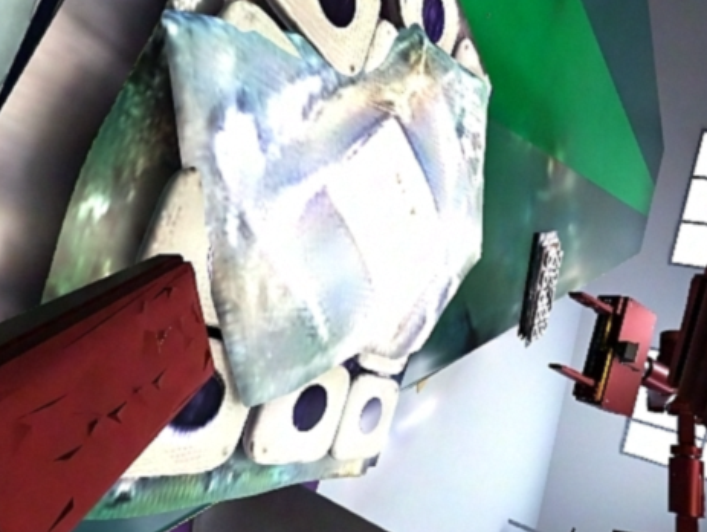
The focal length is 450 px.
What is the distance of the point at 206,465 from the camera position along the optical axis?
132 mm

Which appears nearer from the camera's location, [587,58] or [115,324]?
[115,324]

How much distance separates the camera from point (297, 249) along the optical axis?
14.3 centimetres

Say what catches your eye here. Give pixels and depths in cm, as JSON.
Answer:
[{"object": "plastic bag", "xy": [313, 188], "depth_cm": 14.6}]

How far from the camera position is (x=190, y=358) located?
3.07 inches

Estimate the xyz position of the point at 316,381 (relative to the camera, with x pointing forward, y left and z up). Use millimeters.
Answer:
(165, 9, -45)

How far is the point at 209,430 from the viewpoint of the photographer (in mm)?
132

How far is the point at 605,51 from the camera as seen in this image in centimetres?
112.7

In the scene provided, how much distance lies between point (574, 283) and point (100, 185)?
4.997 ft

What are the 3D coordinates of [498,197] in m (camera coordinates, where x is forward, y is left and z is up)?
(0.697, -0.244, 0.094)

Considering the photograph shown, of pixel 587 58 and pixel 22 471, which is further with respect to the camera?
pixel 587 58

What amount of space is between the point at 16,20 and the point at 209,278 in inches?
3.43

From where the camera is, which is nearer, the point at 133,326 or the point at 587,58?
the point at 133,326

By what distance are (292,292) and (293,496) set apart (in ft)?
2.94

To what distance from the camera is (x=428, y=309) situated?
7.75 inches

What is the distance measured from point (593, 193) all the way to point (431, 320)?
1404 mm

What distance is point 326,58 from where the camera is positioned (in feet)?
0.49

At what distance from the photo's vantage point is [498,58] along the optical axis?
2.034 ft
